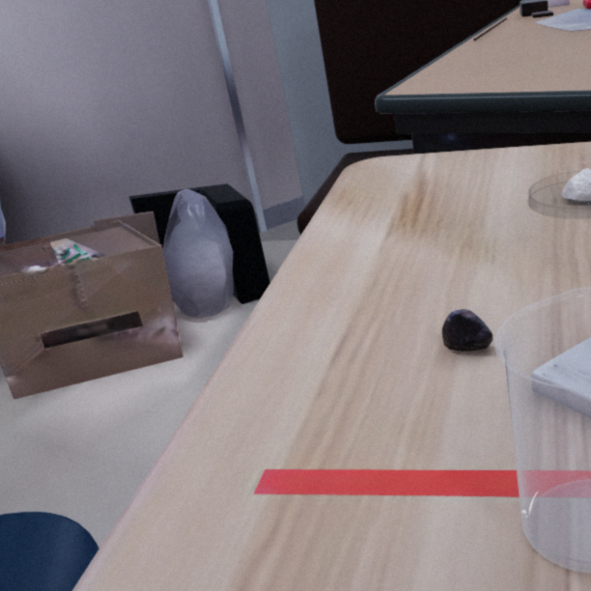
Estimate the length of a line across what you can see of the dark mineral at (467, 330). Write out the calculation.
True span ≈ 2.9 cm
Endpoints: (442, 330), (490, 330)
Span in the image = 490 - 442 = 48 px
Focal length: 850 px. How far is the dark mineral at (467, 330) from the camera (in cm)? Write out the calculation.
Depth = focal length × true span / span in the image = 850 × 2.9 / 48 = 51.4 cm
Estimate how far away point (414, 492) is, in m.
0.40
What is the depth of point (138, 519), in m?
0.41
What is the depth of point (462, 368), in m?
0.50
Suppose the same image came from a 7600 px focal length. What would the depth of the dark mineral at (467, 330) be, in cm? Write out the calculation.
Depth = focal length × true span / span in the image = 7600 × 2.9 / 48 = 459.2 cm
